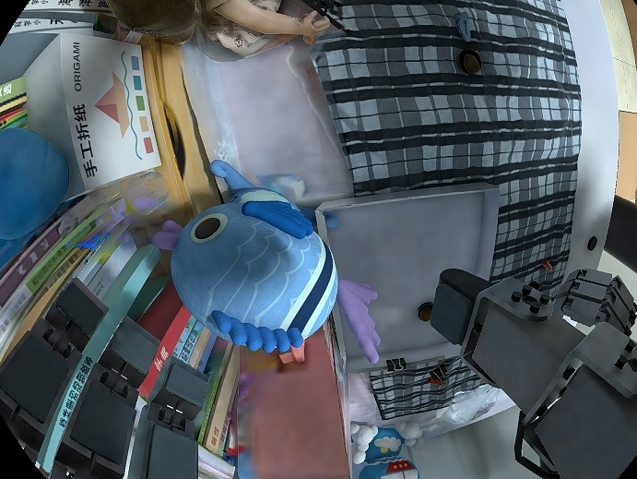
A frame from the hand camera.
| the white origami package located at [94, 130] depth | 12.5 cm |
| the upright book located at [226, 389] camera depth | 29.1 cm |
| the spot at pixel [189, 470] depth | 7.1 cm |
| the clear plastic bag located at [477, 404] to the white origami package located at [94, 130] straight line | 84.0 cm |
| deeper object, the clear plastic bag located at [477, 404] vs the blue plush toy located at [245, 245] | The clear plastic bag |
| 3D dist the blue plush toy located at [245, 245] to the upright book located at [226, 389] | 24.4 cm |
